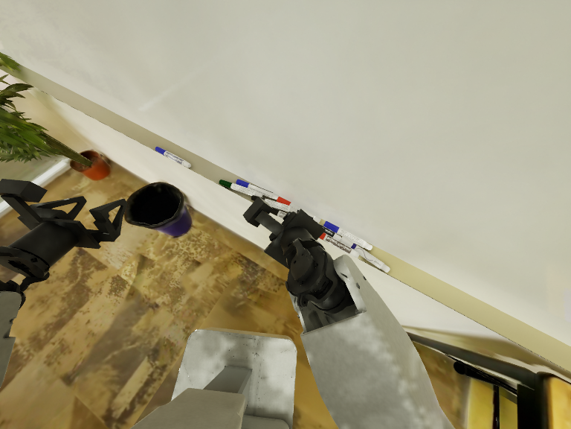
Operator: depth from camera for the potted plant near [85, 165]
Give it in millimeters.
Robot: Roughly 1505 millimeters from the viewpoint.
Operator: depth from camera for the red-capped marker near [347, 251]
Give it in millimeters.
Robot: Roughly 512 millimeters from the viewpoint.
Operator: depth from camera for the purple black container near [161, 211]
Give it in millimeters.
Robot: Roughly 1374 millimeters from the viewpoint.
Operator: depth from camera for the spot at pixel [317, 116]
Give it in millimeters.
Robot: Roughly 320 millimeters from the viewpoint.
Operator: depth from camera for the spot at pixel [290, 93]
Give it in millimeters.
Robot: Roughly 313 millimeters from the viewpoint.
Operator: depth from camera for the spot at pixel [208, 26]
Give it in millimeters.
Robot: Roughly 295 millimeters from the viewpoint.
